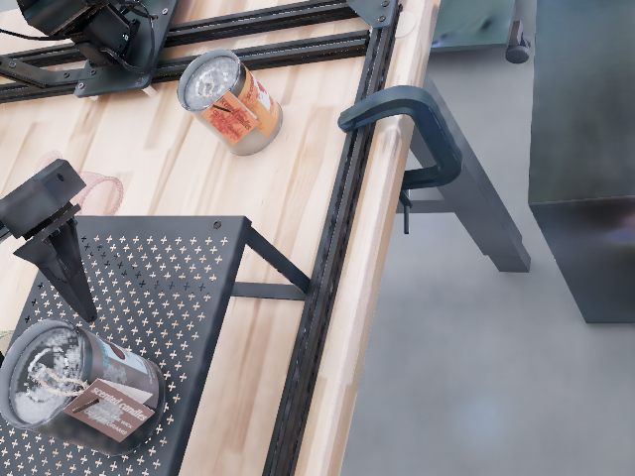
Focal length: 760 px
Depth to the black metal rack at pixel (x=206, y=326), please.
Options: 323 mm | 581 mm | 179 mm
581 mm
Out of the point at (x=367, y=307) and the point at (x=466, y=52), which one is the farther away?
Options: the point at (x=367, y=307) | the point at (x=466, y=52)
the point at (x=466, y=52)
Which has the larger depth value, the point at (x=555, y=409) or the metal can at pixel (x=257, y=143)?
Options: the point at (x=555, y=409) | the metal can at pixel (x=257, y=143)
the point at (x=555, y=409)
From where this photo was taken, how far away is the point at (x=402, y=72)?
Options: 790 mm | 176 mm | 83 mm | 373 mm
790 mm
